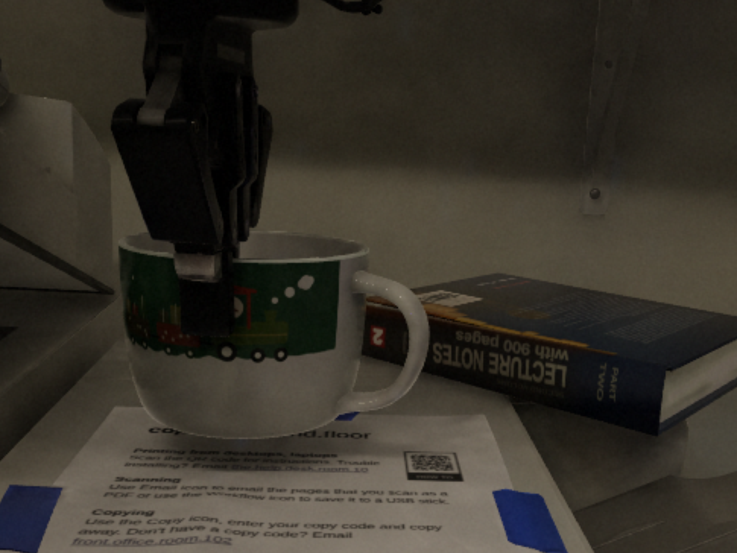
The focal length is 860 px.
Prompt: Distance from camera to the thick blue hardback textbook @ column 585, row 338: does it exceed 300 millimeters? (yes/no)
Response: yes

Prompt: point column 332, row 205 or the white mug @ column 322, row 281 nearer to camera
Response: the white mug @ column 322, row 281

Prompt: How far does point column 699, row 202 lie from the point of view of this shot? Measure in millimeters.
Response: 863 millimeters

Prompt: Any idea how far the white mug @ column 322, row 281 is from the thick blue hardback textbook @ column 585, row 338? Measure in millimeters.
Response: 226 millimeters

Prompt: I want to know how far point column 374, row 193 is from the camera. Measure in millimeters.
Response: 855 millimeters

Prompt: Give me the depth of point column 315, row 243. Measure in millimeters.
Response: 486 millimeters

